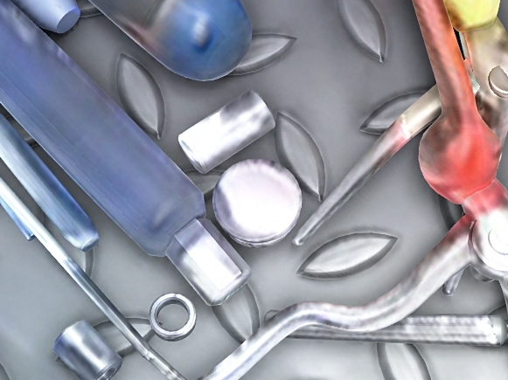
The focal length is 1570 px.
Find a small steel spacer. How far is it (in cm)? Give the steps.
Location: (82, 361)
Endpoints: (64, 330), (110, 379)
Size in the image = √((110 − 64)² + (379 − 330)²) = 67 px
Real size ≈ 1.8 cm
Distance = focal length × real size / size in the image = 1570 × 1.8 / 67 = 42.2 cm
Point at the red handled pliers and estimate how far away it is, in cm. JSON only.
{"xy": [502, 229], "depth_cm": 40.2}
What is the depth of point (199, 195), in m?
0.411
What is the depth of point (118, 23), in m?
0.437
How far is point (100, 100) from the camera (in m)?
0.419
